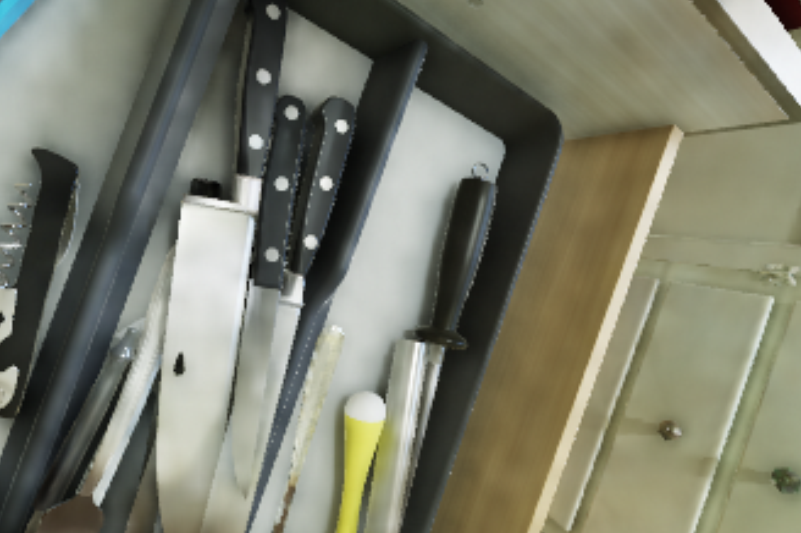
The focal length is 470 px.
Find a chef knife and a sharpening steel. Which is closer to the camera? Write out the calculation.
Chef knife: pixel (211, 248), depth ≈ 24.0 cm
Sharpening steel: pixel (455, 289), depth ≈ 29.9 cm
Comparison: 24.0 < 29.9
Closer to the camera: chef knife
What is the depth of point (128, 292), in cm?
23.8
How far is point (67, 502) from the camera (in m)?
0.224
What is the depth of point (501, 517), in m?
0.286
